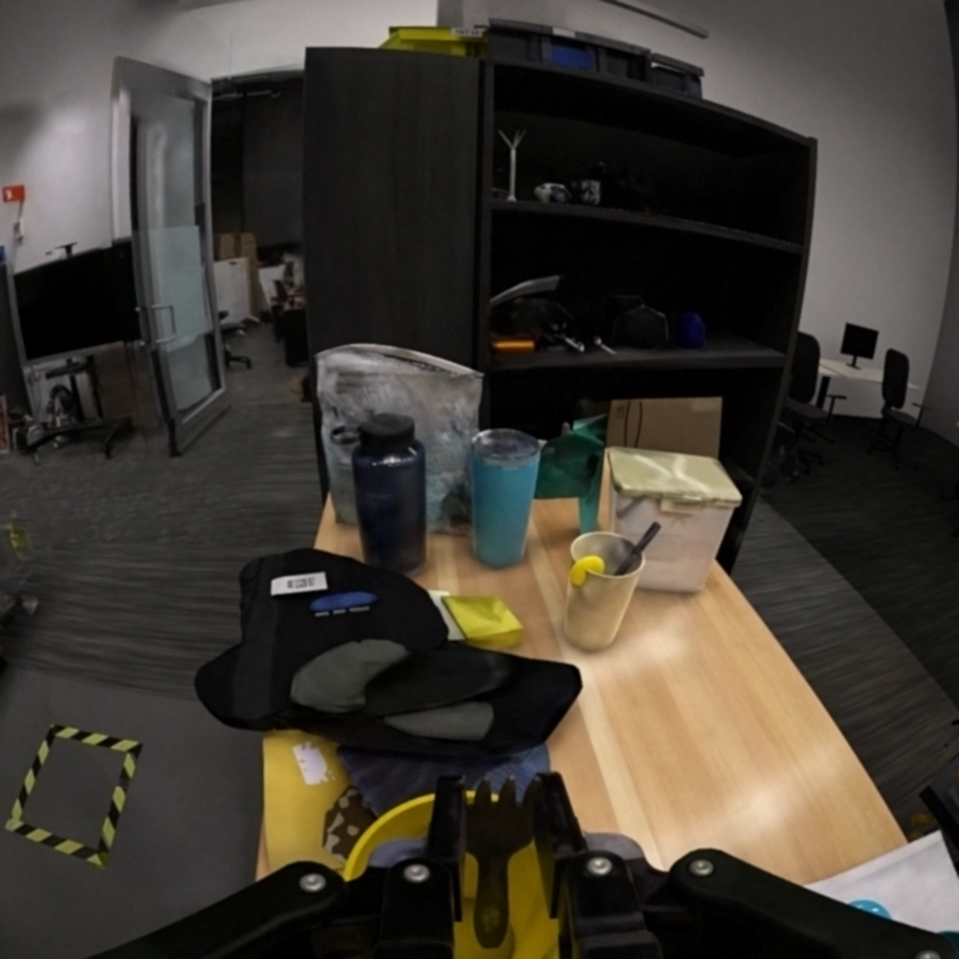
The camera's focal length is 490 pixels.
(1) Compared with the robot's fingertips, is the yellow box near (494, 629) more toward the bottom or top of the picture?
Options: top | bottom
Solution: top
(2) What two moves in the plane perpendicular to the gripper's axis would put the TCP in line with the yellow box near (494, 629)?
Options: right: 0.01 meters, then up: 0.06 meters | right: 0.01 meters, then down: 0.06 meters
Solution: right: 0.01 meters, then down: 0.06 meters
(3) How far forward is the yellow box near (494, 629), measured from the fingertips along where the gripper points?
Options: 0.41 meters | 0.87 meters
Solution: 0.41 meters
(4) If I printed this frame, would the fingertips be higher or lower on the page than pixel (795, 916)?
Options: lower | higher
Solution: higher
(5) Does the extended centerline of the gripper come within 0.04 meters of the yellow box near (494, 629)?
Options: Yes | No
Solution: No
